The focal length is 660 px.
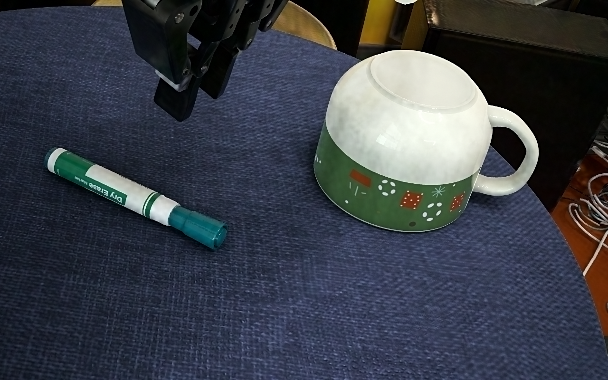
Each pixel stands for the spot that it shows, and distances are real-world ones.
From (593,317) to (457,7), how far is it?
112.4cm

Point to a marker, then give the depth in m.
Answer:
(74,170), 0.434 m

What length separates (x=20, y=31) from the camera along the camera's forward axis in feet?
1.89

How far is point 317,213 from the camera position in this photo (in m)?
0.46

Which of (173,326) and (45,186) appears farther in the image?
(45,186)

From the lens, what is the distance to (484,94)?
4.746 ft

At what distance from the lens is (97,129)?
1.613 ft

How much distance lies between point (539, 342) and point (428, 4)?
3.720ft

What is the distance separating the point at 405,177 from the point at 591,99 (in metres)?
1.17

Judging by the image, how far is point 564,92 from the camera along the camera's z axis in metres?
1.43

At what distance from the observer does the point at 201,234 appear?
1.352 feet

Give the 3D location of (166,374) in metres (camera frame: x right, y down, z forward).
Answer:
(-0.072, 0.097, 0.350)

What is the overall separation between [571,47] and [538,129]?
199mm

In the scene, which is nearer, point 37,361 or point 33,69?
point 37,361

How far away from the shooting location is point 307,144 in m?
0.52

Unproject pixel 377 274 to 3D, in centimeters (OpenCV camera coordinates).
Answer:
(4.7, 5.4, 42.8)

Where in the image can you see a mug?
(415,126)

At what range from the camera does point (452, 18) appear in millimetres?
1393
